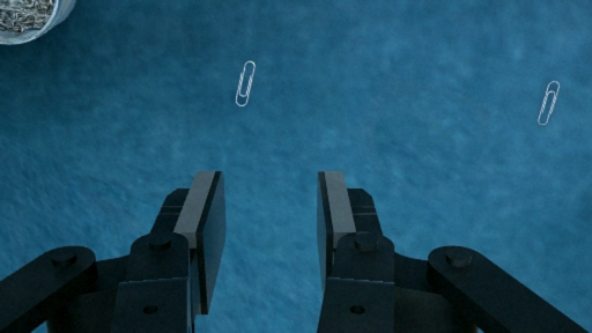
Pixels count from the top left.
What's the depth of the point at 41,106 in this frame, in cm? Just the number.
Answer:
40.2
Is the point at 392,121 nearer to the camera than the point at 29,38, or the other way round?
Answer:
point at 29,38
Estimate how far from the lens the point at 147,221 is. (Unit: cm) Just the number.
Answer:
43.4
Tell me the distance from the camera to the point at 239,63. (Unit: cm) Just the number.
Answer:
39.6
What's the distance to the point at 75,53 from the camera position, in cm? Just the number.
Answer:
39.1
